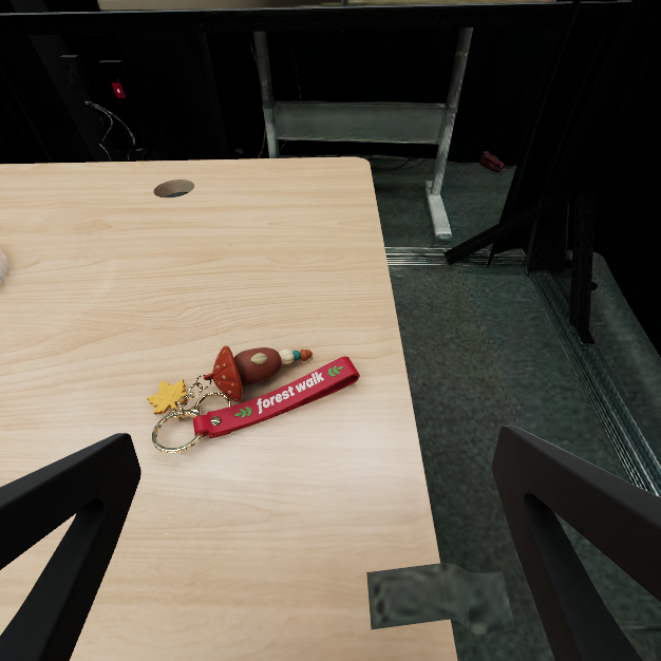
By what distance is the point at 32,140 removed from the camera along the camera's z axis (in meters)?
1.383

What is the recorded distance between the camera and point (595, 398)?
95.5 cm

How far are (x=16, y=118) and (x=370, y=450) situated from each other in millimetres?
1819

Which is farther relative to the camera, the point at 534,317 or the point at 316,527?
the point at 534,317

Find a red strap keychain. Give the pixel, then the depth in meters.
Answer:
(339, 373), 0.240 meters

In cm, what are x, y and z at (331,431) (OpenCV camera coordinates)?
(0.0, 6.3, 22.7)

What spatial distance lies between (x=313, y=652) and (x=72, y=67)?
1.695m

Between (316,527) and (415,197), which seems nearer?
(316,527)

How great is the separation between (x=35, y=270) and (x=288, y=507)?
0.334 meters

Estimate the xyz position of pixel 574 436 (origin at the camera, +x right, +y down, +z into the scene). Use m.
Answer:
(0.612, 0.266, 0.909)

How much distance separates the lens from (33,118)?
1374mm

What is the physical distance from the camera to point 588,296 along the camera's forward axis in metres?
1.072

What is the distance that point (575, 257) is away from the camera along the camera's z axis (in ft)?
3.585

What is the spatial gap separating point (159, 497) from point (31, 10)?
1.836m

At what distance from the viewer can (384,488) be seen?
0.203 meters

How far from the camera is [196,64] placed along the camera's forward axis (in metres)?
1.552

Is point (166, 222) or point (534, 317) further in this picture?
point (534, 317)

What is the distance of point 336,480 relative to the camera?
0.677ft
